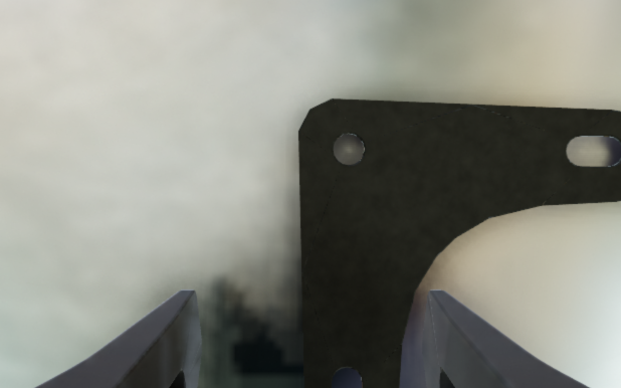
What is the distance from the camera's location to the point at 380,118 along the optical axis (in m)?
0.124

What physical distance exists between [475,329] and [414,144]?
4.7 cm

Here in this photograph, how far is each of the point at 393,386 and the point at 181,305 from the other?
50 mm

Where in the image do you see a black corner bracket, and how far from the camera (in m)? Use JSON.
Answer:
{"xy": [379, 213], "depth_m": 0.124}

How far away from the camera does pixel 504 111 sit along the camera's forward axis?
12.4cm

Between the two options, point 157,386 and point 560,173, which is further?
point 560,173

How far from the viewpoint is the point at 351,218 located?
124 millimetres

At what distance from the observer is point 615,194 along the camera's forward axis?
4.87 inches

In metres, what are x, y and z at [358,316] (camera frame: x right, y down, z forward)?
(0.010, 0.025, 0.123)

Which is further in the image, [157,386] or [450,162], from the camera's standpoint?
[450,162]

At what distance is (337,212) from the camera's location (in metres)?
0.124

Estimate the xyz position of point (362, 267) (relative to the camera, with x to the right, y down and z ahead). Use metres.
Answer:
(0.011, 0.015, 0.124)

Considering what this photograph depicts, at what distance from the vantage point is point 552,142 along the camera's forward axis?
4.87 inches

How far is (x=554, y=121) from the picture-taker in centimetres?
12.4

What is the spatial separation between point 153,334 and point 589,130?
94mm

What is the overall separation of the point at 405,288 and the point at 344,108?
0.039 meters

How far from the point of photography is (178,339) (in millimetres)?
95
